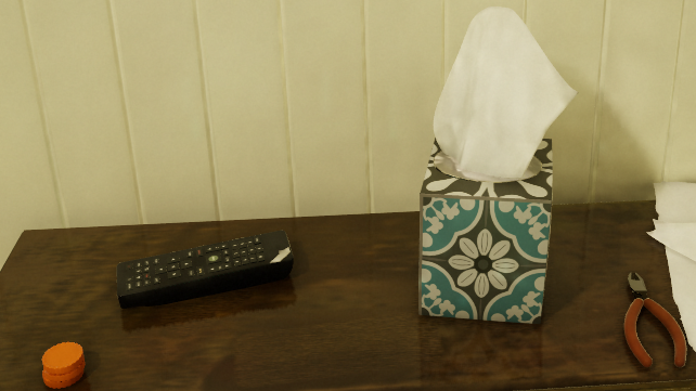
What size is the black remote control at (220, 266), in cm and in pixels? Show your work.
True size: about 16.2 cm
Opposite edges: (117, 288), (292, 252)
Apparent size = sqrt((292 - 117)^2 + (288 - 252)^2) = 179 px
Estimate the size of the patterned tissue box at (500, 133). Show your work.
True size: about 27.5 cm
Opposite edges: (470, 319), (519, 17)
Apparent size = sqrt((519 - 470)^2 + (319 - 17)^2) = 306 px
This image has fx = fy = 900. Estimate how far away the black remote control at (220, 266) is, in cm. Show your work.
Distance = focal length * true size / apparent size = 900 * 16.2 / 179 = 81.5 cm
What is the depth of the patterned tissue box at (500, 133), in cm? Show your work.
Distance = focal length * true size / apparent size = 900 * 27.5 / 306 = 80.9 cm
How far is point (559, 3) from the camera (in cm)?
92.4
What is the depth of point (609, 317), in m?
0.818
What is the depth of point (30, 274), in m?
0.880
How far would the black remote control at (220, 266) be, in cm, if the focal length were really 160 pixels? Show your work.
Distance = focal length * true size / apparent size = 160 * 16.2 / 179 = 14.5 cm
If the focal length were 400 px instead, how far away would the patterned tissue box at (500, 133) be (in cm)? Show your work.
Distance = focal length * true size / apparent size = 400 * 27.5 / 306 = 35.9 cm
